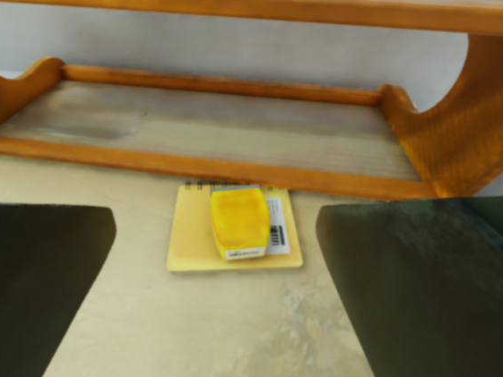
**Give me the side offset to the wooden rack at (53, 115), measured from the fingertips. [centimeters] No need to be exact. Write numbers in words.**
Twenty-one centimetres to the left.

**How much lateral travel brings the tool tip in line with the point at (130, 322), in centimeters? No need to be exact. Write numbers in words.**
Six centimetres to the left.

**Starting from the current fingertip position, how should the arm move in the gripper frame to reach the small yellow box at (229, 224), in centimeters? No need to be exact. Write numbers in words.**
One centimetre to the right / eight centimetres down / seven centimetres forward.

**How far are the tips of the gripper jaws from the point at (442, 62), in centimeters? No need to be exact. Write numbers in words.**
Forty centimetres.

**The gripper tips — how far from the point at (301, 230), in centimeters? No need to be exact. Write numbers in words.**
Sixteen centimetres.

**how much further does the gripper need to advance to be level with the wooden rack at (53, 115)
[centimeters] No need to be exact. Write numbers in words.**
Twenty-three centimetres.

